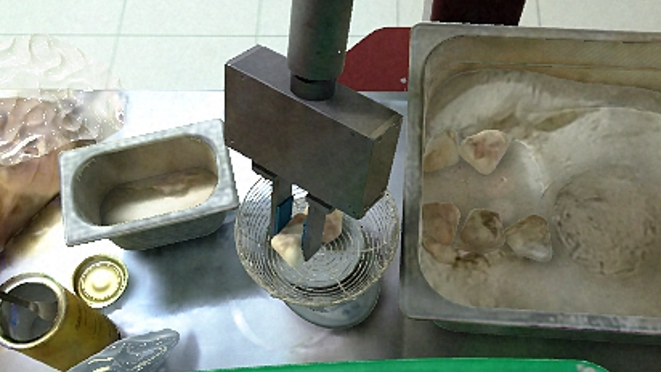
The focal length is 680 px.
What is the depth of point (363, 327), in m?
0.74
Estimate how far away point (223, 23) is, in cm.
195.5
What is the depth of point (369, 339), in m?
0.73
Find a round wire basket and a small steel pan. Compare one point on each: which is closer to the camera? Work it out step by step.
Round wire basket: pixel (246, 265), depth ≈ 67.5 cm
Small steel pan: pixel (100, 181), depth ≈ 75.2 cm
Comparison: 67.5 < 75.2
Closer to the camera: round wire basket
